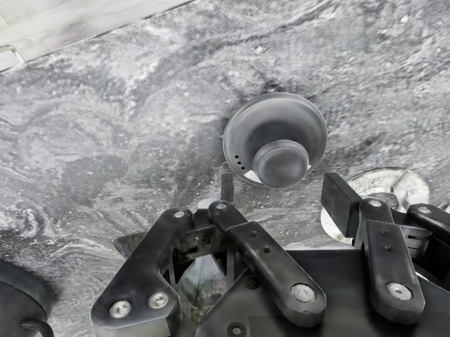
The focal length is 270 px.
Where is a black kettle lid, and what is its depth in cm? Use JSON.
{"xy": [269, 132], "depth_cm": 19.5}
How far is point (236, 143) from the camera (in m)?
0.202
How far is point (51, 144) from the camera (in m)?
0.225
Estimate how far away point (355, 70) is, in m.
0.190
